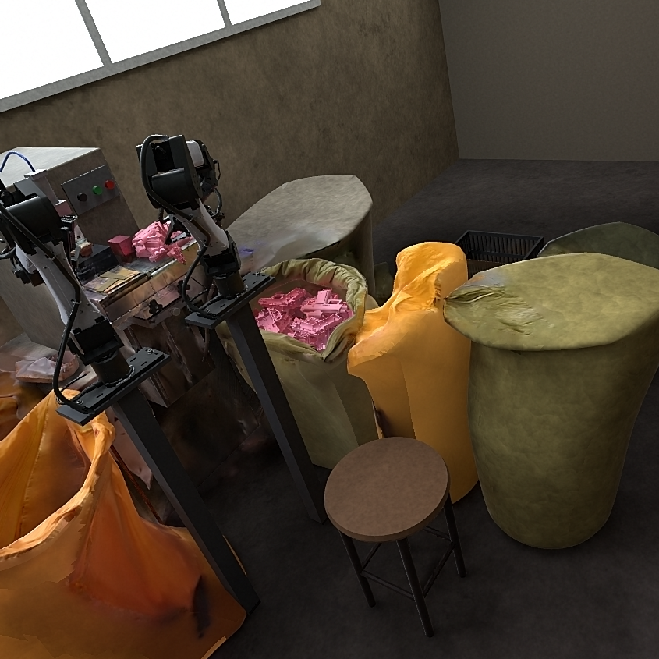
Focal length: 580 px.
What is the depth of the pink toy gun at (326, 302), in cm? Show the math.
Actual span ≈ 11.7 cm
Opposite edges: (303, 307), (340, 300)
Span in pixels = √((340 − 303)² + (307 − 300)²) = 38 px
Distance = focal length × actual span ÷ span in pixels = 580 × 11.7 ÷ 38 = 178.6 cm
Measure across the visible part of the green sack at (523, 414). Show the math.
Actual span ≈ 78.1 cm
Opposite edges: (488, 510), (583, 252)
Span in pixels = √((583 − 488)² + (510 − 252)²) = 275 px
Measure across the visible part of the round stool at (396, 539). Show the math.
Actual span ≈ 29.6 cm
Opposite edges: (345, 548), (457, 529)
Span in pixels = √((457 − 345)² + (548 − 529)²) = 114 px
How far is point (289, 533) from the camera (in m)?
1.897
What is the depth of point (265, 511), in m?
1.994
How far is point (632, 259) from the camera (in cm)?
200.6
